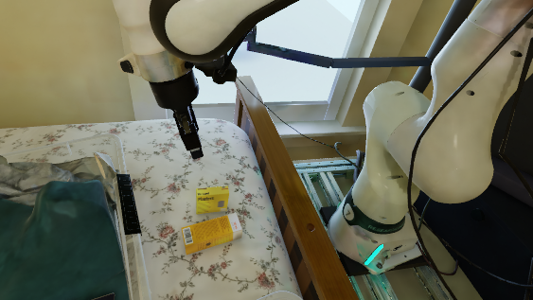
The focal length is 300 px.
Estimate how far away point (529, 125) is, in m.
0.66
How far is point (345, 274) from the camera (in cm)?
58.5
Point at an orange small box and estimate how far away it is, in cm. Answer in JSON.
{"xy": [229, 222], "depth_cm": 72.7}
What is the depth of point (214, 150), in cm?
96.0
